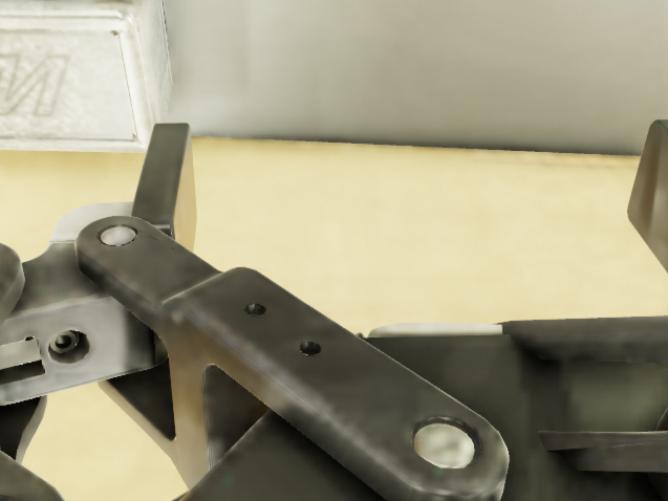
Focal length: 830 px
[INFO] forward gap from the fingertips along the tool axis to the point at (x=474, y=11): 8 cm
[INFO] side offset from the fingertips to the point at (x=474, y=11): 3 cm to the right
